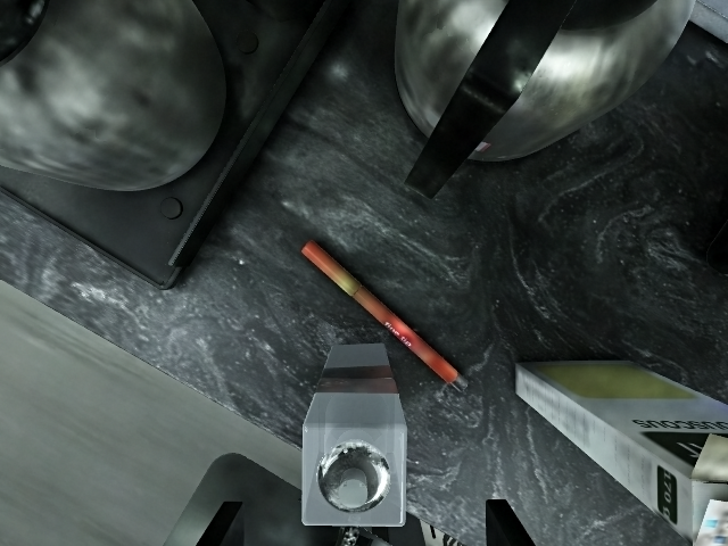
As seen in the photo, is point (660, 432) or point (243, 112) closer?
point (660, 432)

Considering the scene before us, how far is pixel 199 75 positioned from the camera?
23.2 centimetres

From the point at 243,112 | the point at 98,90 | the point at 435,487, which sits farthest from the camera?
the point at 435,487

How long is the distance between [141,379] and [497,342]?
125.4cm

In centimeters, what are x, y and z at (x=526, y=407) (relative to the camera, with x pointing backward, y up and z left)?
(-30.6, -11.6, -13.9)

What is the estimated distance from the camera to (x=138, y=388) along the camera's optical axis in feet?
3.867

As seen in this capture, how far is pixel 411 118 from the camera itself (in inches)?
11.52

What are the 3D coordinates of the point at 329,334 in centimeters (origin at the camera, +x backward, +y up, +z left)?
(-30.4, -5.3, 3.0)

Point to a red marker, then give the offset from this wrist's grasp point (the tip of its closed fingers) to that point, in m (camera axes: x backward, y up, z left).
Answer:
[415, 344], offset (-0.151, 0.034, -0.042)

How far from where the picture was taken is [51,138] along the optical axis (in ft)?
0.603

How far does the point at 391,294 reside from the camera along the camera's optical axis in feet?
0.992

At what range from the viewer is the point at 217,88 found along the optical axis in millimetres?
259

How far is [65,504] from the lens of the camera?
119.2cm

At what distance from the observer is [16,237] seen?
300 millimetres

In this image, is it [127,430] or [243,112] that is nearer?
[243,112]

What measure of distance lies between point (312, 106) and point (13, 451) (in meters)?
1.611

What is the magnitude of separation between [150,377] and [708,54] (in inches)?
56.24

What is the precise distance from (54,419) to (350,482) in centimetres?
151.5
